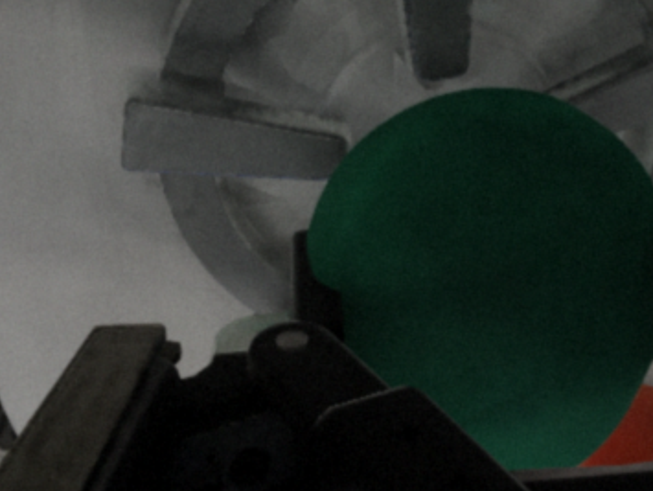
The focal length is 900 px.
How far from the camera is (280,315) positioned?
0.441 feet

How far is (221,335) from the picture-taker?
13.1 cm

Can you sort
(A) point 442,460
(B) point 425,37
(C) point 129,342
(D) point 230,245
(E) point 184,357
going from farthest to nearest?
1. (E) point 184,357
2. (D) point 230,245
3. (B) point 425,37
4. (C) point 129,342
5. (A) point 442,460

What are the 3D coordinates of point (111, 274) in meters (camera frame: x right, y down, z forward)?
(-0.057, 0.008, 0.238)

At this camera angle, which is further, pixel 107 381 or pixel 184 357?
pixel 184 357

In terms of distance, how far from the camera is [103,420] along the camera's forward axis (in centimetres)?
9.5

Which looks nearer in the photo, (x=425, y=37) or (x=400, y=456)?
(x=400, y=456)

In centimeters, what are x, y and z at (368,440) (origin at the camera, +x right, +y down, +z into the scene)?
(0.4, 1.9, 8.9)

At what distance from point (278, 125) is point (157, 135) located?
0.025 m

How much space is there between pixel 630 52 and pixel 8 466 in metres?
0.151

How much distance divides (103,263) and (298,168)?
7.0 centimetres

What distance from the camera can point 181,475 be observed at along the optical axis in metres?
0.110

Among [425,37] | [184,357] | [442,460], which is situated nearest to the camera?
[442,460]

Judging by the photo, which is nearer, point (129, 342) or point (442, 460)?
point (442, 460)

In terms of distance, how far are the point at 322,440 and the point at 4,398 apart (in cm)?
19.1

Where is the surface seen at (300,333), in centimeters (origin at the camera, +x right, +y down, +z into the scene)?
(-0.3, 1.2, 11.7)

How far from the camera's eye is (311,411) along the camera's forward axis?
0.334ft

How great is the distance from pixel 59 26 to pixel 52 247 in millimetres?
60

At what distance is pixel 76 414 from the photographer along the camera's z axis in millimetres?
97

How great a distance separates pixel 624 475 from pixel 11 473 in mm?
62

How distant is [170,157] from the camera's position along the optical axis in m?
0.189

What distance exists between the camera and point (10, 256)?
0.763 feet

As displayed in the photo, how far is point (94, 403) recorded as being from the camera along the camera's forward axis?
0.323 feet
